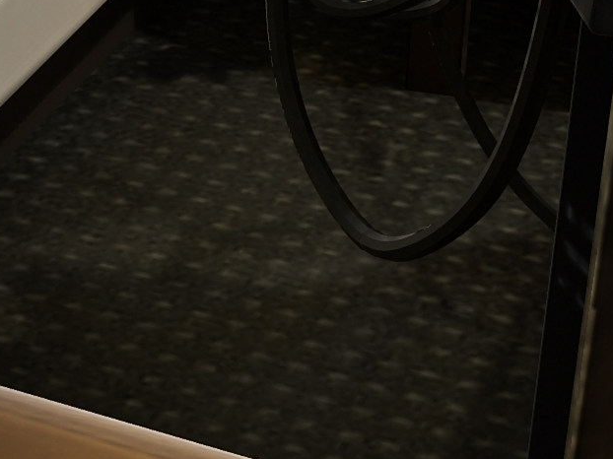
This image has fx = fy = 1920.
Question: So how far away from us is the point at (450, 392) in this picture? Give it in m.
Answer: approximately 1.27 meters

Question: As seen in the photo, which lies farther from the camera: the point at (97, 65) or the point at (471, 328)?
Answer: the point at (97, 65)

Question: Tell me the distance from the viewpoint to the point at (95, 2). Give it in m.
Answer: approximately 1.30 meters

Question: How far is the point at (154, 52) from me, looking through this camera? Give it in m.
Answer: approximately 1.63 meters

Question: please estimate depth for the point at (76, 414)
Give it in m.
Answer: approximately 0.17 meters

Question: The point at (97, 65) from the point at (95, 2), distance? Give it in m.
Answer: approximately 0.30 meters

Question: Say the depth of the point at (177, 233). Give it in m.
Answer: approximately 1.41 meters

